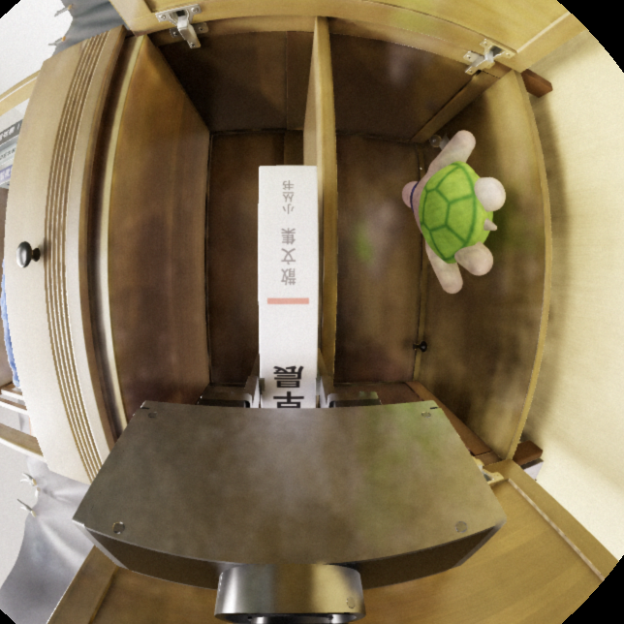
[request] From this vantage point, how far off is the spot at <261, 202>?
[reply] 0.160 meters
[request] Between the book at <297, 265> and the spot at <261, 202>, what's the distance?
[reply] 0.044 meters
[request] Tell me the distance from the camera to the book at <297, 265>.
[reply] 0.167 meters
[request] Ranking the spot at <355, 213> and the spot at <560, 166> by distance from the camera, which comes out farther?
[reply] The spot at <355, 213>
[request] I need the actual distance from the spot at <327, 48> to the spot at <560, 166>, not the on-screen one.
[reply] 0.358 meters
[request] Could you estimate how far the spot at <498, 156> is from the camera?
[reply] 0.310 meters
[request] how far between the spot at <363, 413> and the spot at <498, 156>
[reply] 0.414 meters
